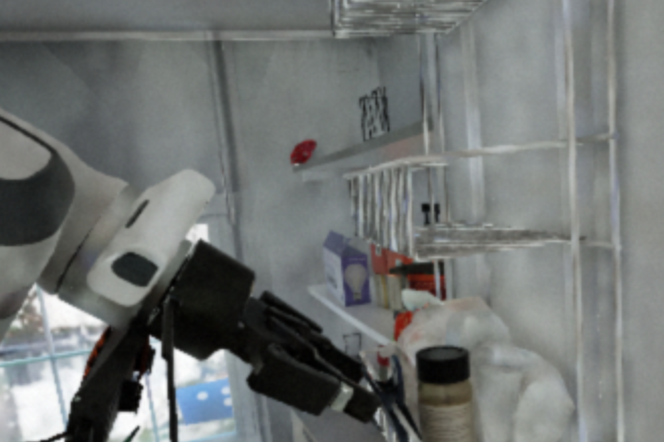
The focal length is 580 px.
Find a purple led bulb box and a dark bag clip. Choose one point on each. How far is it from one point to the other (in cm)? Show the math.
Purple led bulb box: pixel (350, 281), depth ~ 147.4 cm
Dark bag clip: pixel (390, 392), depth ~ 47.3 cm
Gap across the image ~ 13.7 cm
Depth gap = 147.4 - 47.3 = 100.1 cm
Straight-line distance = sqrt(gap across the image**2 + depth gap**2) = sqrt(13.7**2 + 100.1**2) = 101.0 cm
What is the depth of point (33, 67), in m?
1.54
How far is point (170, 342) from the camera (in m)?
0.33
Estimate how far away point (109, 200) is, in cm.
35.2
